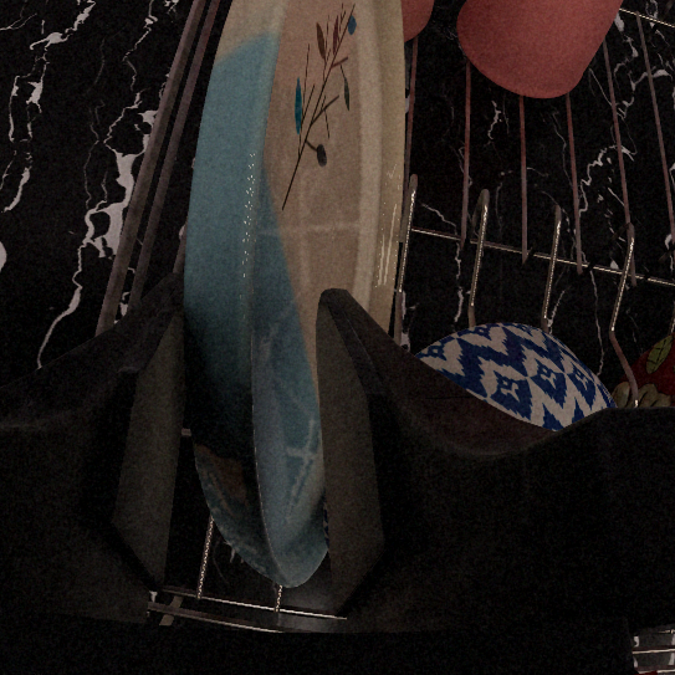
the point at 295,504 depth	21.0 centimetres
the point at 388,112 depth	28.7 centimetres
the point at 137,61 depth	34.8 centimetres
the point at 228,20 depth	12.1 centimetres
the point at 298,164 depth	16.6 centimetres
